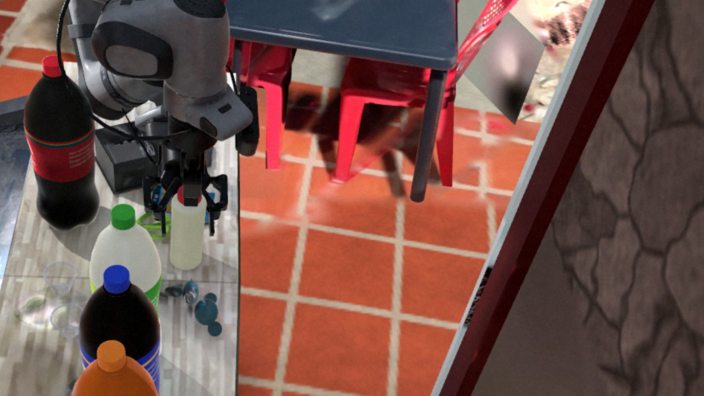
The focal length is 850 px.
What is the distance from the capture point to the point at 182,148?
1.24m

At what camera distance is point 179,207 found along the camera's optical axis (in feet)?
4.42

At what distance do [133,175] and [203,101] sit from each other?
0.42 meters

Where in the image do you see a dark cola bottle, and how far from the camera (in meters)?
[51, 108], 1.270 meters

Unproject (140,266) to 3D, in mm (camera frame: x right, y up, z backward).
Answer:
(-276, -88, -1097)

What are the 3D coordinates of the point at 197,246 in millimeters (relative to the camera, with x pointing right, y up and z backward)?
(-260, -80, -1411)

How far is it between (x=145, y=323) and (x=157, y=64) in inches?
13.30

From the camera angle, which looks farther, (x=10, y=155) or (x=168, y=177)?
(x=10, y=155)

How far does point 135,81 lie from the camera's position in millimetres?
1395

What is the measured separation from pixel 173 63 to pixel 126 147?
1.615 feet

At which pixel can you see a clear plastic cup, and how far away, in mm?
(68, 313), 1315 mm

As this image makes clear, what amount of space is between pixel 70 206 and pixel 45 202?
0.142 feet

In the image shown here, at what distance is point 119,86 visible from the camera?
4.634 feet

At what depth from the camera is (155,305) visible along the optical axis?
1.18 m

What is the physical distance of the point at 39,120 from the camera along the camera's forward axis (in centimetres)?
127.8

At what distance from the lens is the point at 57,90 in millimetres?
1267

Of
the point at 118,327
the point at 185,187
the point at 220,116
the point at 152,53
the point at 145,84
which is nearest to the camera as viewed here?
the point at 118,327

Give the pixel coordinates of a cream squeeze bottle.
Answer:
[186,243]

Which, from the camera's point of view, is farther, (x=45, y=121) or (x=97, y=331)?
(x=45, y=121)

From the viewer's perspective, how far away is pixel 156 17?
3.587ft
